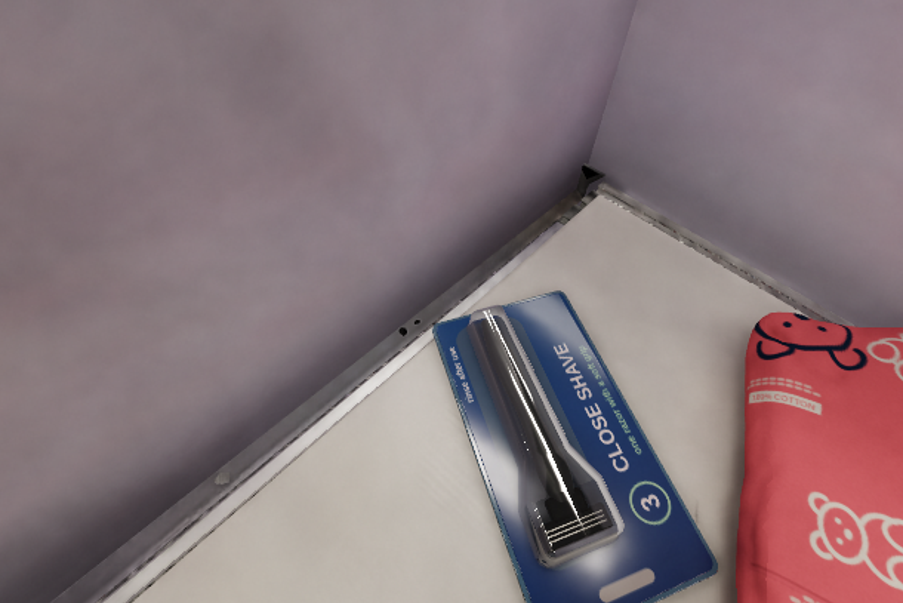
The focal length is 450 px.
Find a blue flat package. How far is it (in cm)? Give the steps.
Pixel: (524, 400)
Opposite edges: (487, 491), (636, 420)
Apparent size = √((636 − 487)² + (491 − 420)²) = 165 px
Real size ≈ 10.5 cm
Distance from the camera = focal length × real size ÷ apparent size = 450 × 10.5 ÷ 165 = 28.6 cm
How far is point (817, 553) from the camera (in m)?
0.213
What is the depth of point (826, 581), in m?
0.207
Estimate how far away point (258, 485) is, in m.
0.275
